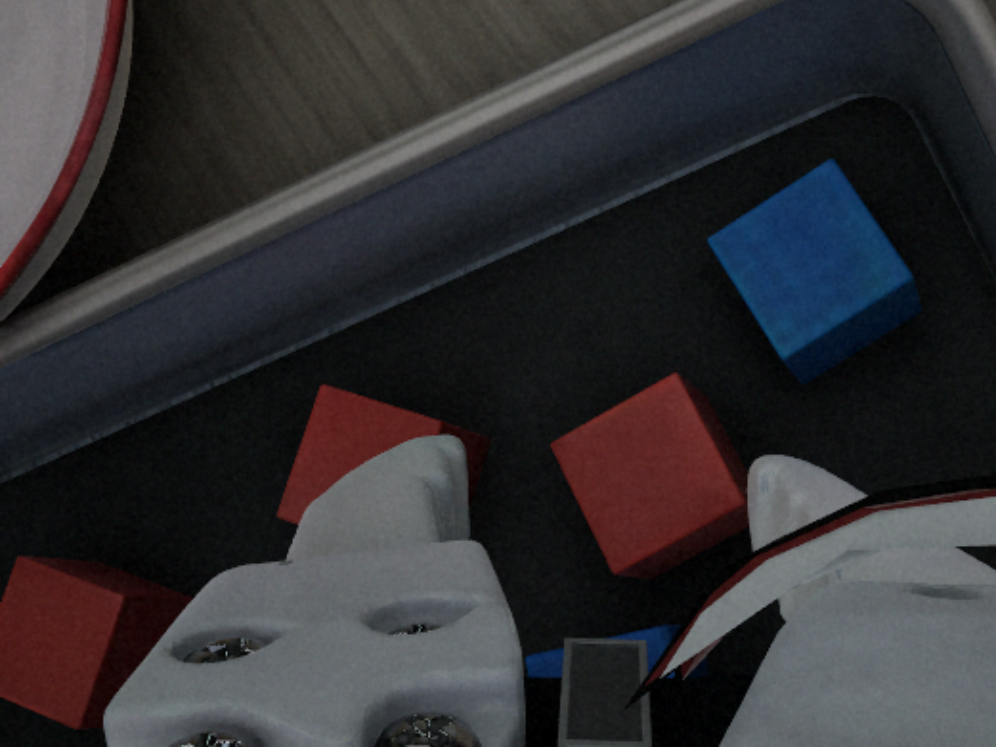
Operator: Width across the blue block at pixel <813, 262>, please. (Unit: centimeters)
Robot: roughly 2.0 cm
